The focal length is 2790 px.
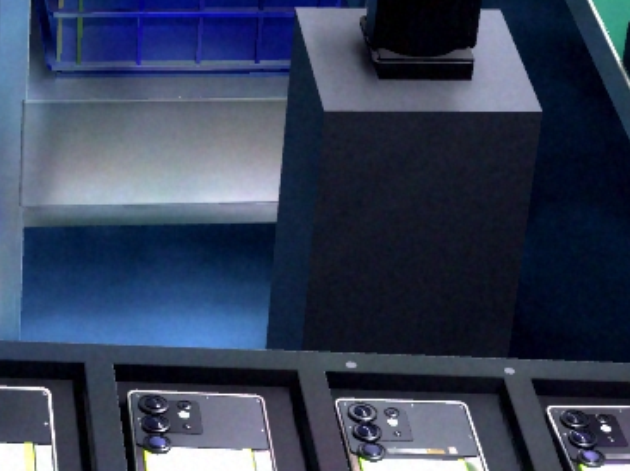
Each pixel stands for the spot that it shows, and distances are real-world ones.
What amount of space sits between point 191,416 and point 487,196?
33.6 centimetres

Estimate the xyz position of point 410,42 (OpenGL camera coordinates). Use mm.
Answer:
(61, 123, -1774)

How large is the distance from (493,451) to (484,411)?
3.8 centimetres

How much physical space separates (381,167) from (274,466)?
318 mm

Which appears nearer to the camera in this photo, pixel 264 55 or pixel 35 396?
pixel 35 396

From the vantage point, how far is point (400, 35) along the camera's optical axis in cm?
177.4

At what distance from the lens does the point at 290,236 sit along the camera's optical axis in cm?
188.4

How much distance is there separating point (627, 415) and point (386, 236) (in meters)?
0.26

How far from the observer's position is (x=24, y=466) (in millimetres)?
1477

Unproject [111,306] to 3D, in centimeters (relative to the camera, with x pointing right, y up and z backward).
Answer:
(-20.7, -7.3, -283.5)

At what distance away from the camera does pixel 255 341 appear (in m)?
2.80

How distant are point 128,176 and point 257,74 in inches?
6.18

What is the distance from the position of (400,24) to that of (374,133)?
0.07 m

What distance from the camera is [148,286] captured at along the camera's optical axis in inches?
113.13

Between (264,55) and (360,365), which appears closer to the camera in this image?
(360,365)

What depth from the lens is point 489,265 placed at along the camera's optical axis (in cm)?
182.0

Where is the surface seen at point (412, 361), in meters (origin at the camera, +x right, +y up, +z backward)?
(0.056, -0.073, -1.605)

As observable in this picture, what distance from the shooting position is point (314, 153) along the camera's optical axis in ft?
5.84

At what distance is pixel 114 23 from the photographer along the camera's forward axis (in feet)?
8.58

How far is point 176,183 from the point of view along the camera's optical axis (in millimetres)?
2669
